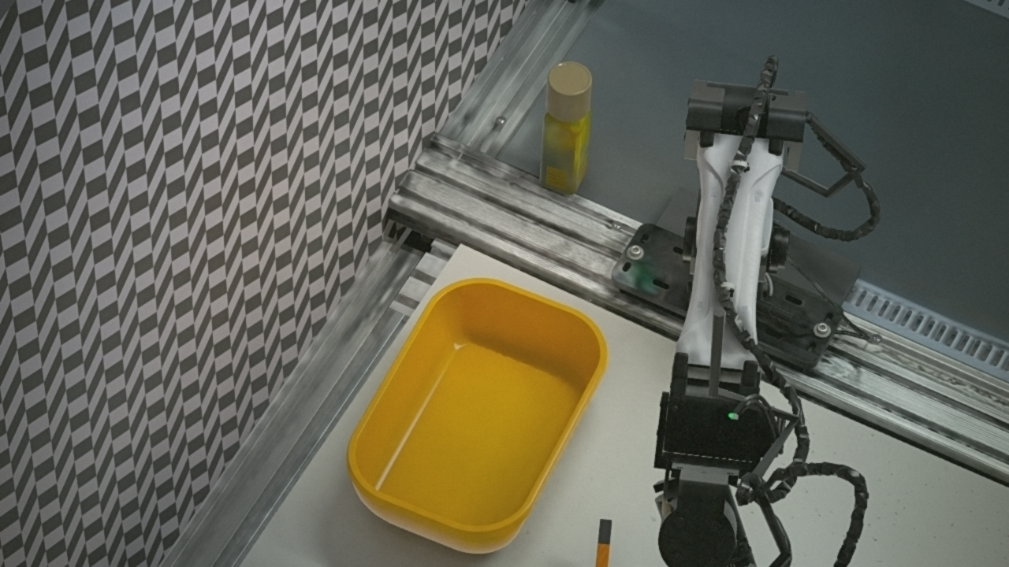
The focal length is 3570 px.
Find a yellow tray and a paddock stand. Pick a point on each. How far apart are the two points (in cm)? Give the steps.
Yellow tray: pixel (446, 416), depth ≈ 307.0 cm
Paddock stand: pixel (605, 523), depth ≈ 295.2 cm
Gap across the image ≈ 15.8 cm
Depth gap = 307.0 − 295.2 = 11.8 cm
Total distance = √(gap across the image² + depth gap²) = √(15.8² + 11.8²) = 19.7 cm
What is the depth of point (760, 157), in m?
2.689
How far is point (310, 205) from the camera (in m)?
3.018
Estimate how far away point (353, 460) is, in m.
2.967
